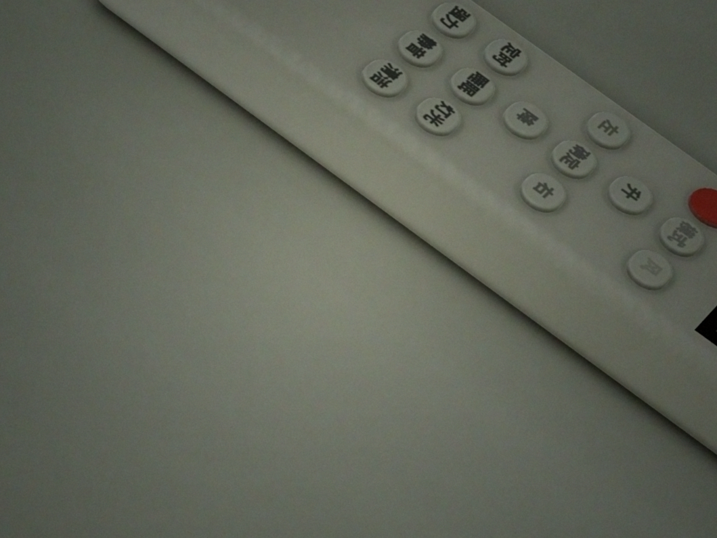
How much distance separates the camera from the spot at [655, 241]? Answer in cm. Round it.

Roughly 57 cm.

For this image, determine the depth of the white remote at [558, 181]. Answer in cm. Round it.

Roughly 57 cm.

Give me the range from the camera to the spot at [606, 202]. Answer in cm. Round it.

Roughly 57 cm.

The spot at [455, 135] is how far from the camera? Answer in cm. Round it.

Roughly 57 cm.

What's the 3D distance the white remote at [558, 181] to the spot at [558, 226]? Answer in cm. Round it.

Roughly 1 cm.

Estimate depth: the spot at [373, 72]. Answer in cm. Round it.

Roughly 58 cm.

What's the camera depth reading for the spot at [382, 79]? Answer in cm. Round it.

Roughly 58 cm.

